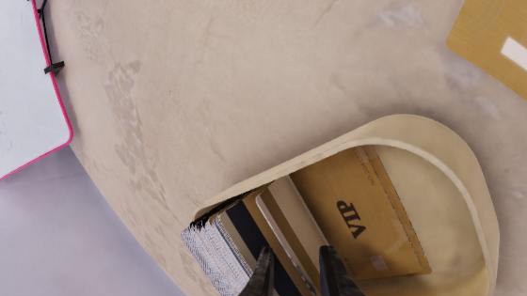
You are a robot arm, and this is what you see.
[INFO] EE vertical move in image to aim at the gold credit card at pixel (371, 151): Up.
[INFO] the credit card at pixel (276, 208) L/R of the fingertips: Left.
[INFO] the credit card at pixel (276, 208) offset from the jaw tips along pointing direction: 0.9 centimeters.
[INFO] TCP line-up move for the spot at (213, 115): Left 5.9 centimeters; up 6.5 centimeters.
[INFO] the credit card at pixel (276, 208) up/down offset (gripper frame): Up 3.1 centimeters.
